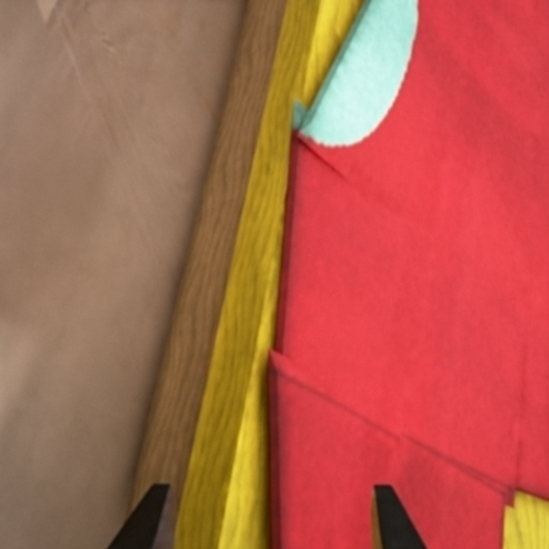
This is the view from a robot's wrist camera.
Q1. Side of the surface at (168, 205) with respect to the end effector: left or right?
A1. left

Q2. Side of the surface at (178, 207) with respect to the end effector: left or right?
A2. left

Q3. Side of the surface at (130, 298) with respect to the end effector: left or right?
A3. left

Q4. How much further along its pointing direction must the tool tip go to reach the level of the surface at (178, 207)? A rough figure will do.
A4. 0.16 meters

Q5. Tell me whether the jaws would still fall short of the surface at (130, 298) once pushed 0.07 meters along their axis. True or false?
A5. true

